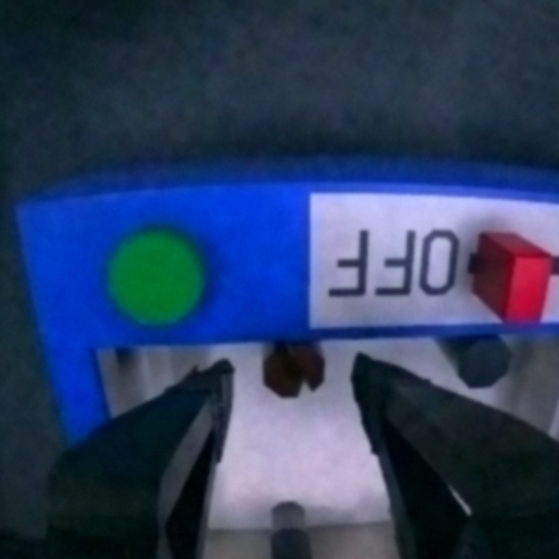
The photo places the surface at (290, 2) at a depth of 16.4 centimetres.
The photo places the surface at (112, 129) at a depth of 17.7 centimetres.
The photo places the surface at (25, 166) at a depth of 17.9 centimetres.
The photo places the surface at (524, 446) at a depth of 7.5 centimetres.
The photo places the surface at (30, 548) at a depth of 23.9 centimetres.
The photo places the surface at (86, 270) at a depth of 12.1 centimetres.
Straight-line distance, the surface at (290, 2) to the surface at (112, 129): 8.3 centimetres.
